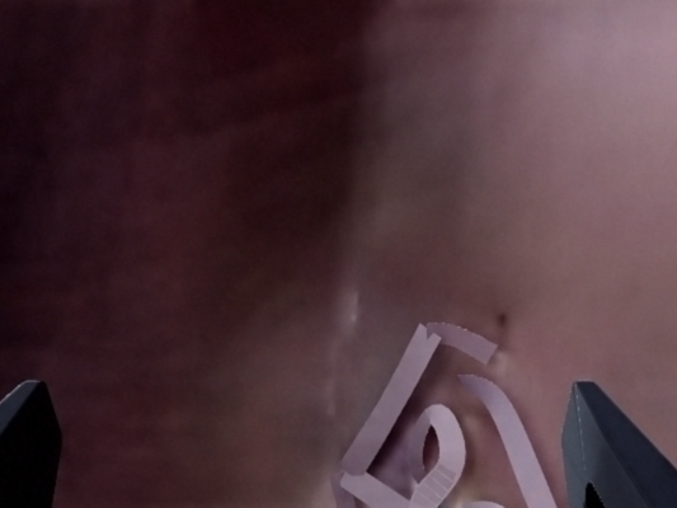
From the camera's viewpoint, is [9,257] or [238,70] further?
[9,257]

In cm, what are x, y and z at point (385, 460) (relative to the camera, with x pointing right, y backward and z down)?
(5.3, -102.3, 23.4)

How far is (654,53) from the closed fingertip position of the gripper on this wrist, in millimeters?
878

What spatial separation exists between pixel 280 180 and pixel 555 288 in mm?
391

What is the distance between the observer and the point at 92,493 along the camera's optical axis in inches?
49.44

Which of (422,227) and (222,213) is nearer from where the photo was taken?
(422,227)

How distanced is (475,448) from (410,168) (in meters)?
0.33

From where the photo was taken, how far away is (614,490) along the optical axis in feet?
0.38

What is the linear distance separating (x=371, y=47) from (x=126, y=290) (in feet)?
1.59

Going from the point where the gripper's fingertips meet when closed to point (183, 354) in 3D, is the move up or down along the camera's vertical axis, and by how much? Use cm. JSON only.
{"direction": "down", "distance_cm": 11.0}

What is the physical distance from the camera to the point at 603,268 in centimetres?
92.0

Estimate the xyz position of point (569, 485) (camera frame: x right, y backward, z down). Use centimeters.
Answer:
(3.5, -13.7, 3.5)

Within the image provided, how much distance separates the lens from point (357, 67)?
111.4cm

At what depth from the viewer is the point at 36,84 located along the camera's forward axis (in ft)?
4.71

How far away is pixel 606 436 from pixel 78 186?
131.2 centimetres

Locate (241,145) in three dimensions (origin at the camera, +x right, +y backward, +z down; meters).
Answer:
(-0.127, -1.196, -0.143)

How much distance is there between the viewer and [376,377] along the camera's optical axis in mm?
1043

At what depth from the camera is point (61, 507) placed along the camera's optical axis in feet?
4.21

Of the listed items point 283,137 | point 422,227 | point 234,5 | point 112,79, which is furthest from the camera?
point 112,79

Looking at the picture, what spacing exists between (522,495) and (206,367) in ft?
1.47

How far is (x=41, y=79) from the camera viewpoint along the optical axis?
143.1 cm

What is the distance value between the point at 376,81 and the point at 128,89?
420 millimetres

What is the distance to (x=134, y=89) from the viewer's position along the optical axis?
131.8 centimetres

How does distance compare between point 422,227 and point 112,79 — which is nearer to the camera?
point 422,227

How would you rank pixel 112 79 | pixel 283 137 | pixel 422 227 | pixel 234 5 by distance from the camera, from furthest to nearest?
pixel 112 79, pixel 234 5, pixel 283 137, pixel 422 227

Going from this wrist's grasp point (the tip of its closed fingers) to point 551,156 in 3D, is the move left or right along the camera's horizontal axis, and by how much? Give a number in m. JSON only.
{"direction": "right", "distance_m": 0.233}

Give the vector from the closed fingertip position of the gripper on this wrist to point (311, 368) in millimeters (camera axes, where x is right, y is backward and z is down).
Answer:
(-28, -952, 115)
